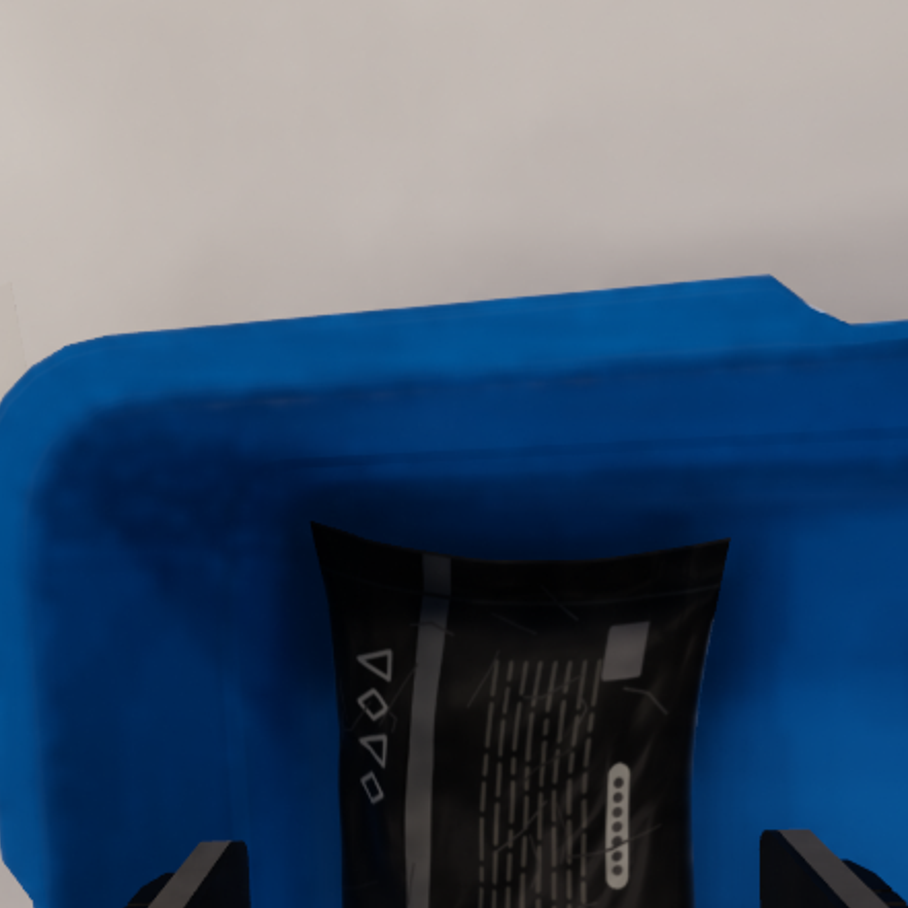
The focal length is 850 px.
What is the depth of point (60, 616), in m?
0.136
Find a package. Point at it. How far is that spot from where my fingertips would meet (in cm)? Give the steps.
Where the fingertips would meet: at (501, 875), depth ≈ 14.8 cm
Package: at (556, 750), depth ≈ 15.5 cm
Ahead = object depth - fingertip depth = 15.5 - 14.8 = 0.7 cm
Right of the fingertips ≈ 1.0 cm
Down from the fingertips ≈ -2.0 cm
Distance = √(ahead² + right² + down²) = √(0.7² + 1.0² + (-2.0)²) = 2.3 cm
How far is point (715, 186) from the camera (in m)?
0.174
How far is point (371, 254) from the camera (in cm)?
19.1
